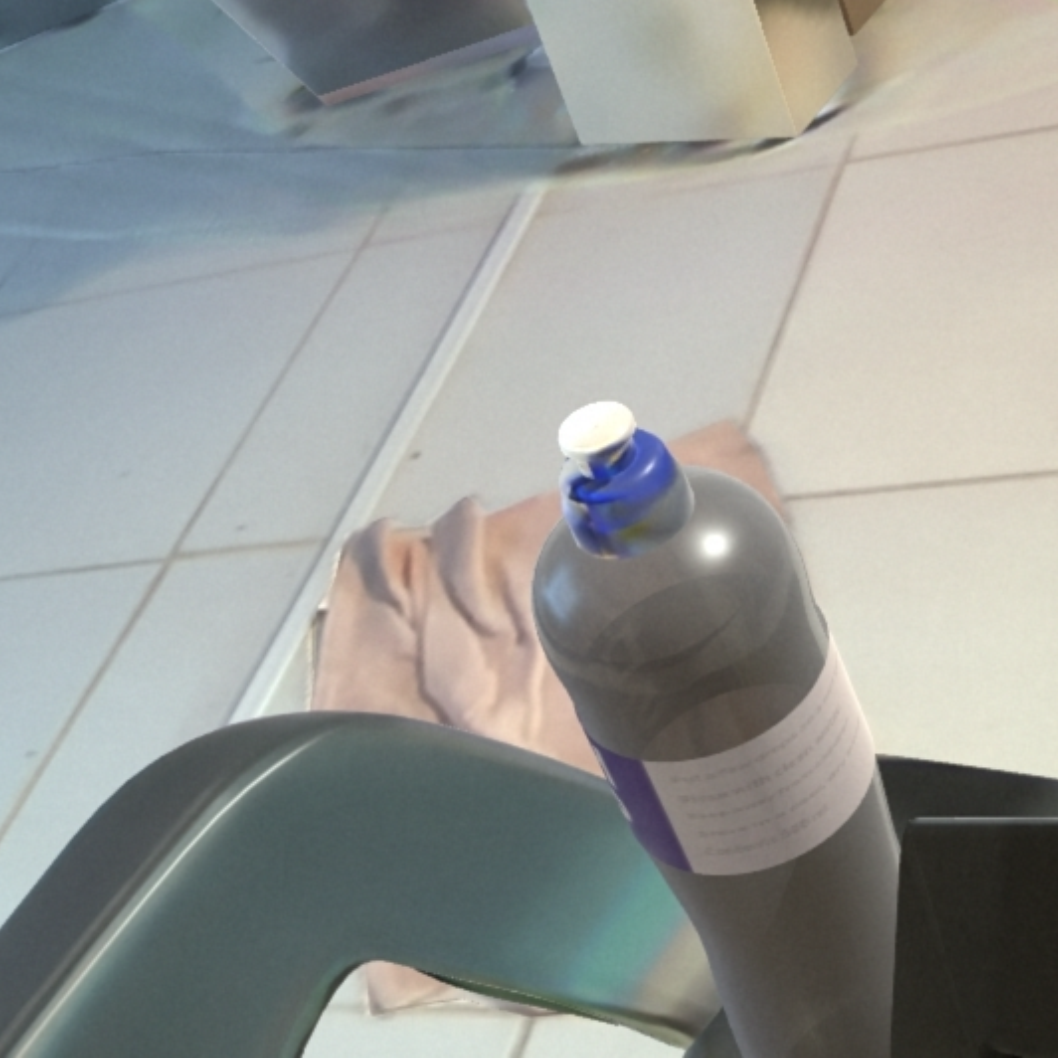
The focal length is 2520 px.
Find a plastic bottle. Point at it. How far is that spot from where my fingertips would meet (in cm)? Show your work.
Where the fingertips would meet: at (303, 980), depth ≈ 12.6 cm
Plastic bottle: at (814, 850), depth ≈ 53.7 cm
Forward = object depth - fingertip depth = 53.7 - 12.6 = 41.1 cm
Right of the fingertips ≈ 11.7 cm
Down from the fingertips ≈ 7.7 cm
Total distance = √(forward² + right² + down²) = √(41.1² + 11.7² + 7.7²) = 43.4 cm
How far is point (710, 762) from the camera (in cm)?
52.1
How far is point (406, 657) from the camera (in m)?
1.544
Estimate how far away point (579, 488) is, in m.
0.510
